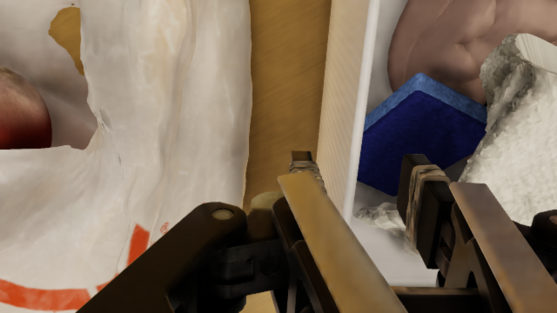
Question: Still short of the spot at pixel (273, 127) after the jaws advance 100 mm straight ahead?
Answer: Yes

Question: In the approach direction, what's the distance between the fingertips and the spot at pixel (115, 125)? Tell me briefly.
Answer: 75 mm more.

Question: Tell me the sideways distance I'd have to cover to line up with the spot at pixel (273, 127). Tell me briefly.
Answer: Approximately 28 mm left.

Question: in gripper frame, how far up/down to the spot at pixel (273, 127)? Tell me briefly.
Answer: Shift 55 mm down.

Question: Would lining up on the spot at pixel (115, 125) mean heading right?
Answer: No

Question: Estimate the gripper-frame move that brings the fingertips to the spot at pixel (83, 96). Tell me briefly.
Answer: Go 166 mm left, 26 mm down and 191 mm forward.

